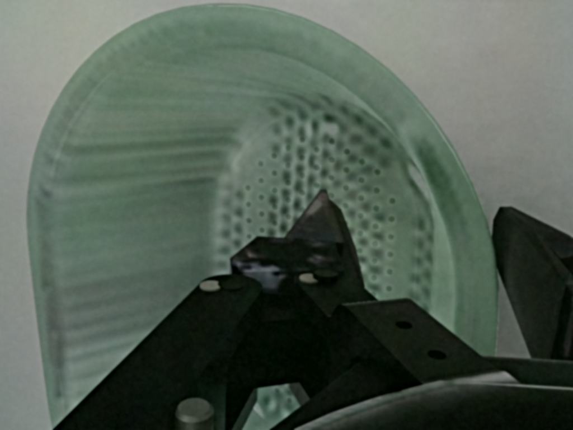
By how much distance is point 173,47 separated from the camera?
0.202 meters

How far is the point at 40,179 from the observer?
0.779 feet

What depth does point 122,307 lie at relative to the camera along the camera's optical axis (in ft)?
0.919

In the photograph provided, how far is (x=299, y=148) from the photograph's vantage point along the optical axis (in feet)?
0.955

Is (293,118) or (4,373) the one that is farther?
(4,373)

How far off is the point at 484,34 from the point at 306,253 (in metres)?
0.167

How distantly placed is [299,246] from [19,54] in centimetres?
29.5

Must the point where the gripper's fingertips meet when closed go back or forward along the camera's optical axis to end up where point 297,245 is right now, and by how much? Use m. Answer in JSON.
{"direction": "back", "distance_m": 0.070}

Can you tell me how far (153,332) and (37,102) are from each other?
12.05 inches

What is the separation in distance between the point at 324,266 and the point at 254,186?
18.8cm

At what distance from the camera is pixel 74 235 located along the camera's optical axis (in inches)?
9.95

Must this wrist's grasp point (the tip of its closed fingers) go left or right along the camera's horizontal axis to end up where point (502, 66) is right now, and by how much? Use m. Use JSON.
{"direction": "right", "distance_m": 0.050}

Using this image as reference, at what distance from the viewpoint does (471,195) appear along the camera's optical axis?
0.170 m

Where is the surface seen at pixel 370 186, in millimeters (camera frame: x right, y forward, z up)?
(40, 281, 13)

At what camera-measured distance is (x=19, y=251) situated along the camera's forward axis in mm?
395

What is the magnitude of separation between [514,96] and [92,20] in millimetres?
225

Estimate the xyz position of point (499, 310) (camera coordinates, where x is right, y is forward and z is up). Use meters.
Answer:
(0.099, 0.274, -0.044)

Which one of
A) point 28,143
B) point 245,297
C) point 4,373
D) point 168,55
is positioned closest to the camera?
point 245,297

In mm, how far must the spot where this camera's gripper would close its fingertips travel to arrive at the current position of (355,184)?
85

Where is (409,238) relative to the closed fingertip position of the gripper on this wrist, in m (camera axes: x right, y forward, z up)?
(0.017, 0.078, -0.009)

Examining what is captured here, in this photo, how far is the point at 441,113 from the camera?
264 mm

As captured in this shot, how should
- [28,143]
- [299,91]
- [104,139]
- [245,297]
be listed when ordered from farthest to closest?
[28,143], [299,91], [104,139], [245,297]

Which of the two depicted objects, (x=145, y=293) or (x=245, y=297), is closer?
(x=245, y=297)

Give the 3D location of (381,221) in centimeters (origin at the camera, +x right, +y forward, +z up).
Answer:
(4.5, 28.3, -0.3)

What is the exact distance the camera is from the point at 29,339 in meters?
0.412

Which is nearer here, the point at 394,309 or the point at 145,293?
the point at 394,309

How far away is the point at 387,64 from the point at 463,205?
0.116 meters
